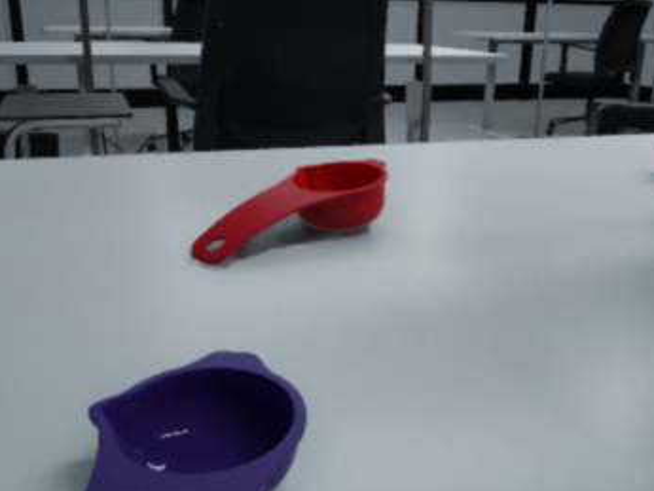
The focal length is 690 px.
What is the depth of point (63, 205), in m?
0.46
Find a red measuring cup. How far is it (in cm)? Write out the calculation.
Pixel: (332, 209)
Endpoints: (208, 227), (384, 183)
Size in pixels = √((384 - 208)² + (227 - 183)²) = 181 px
Actual size ≈ 10.3 cm
Depth = focal length · actual size / size in pixels = 690 · 10.3 / 181 = 39.3 cm
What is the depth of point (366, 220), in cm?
40.4
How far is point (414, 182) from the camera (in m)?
0.54
